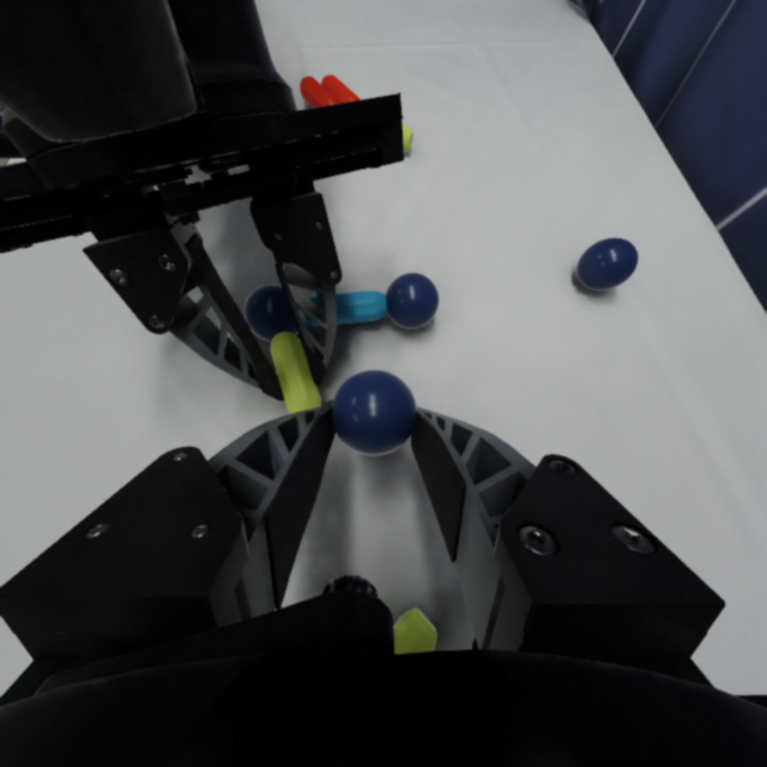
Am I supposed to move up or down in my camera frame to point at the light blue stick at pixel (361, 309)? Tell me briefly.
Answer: Move up in the image.
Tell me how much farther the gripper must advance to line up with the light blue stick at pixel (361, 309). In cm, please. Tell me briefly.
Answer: The light blue stick at pixel (361, 309): 6.8 cm.
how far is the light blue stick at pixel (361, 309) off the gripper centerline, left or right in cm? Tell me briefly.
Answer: From here, 0.8 cm to the left.
